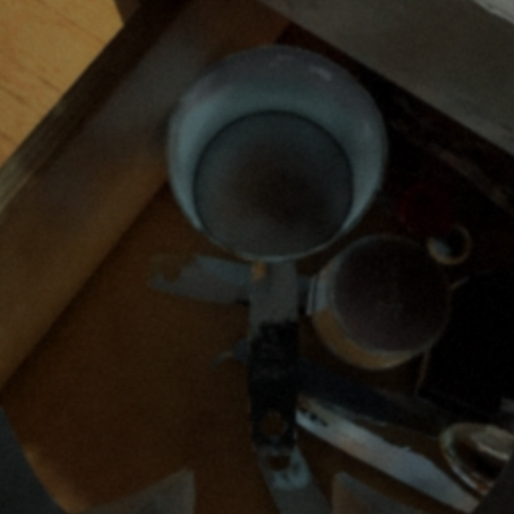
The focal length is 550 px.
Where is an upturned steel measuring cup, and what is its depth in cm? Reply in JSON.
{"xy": [383, 291], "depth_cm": 20.3}
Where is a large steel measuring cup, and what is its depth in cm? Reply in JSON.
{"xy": [250, 121], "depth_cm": 25.9}
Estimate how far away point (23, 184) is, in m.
0.16
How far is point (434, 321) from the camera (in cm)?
20.1
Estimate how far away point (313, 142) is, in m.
0.26
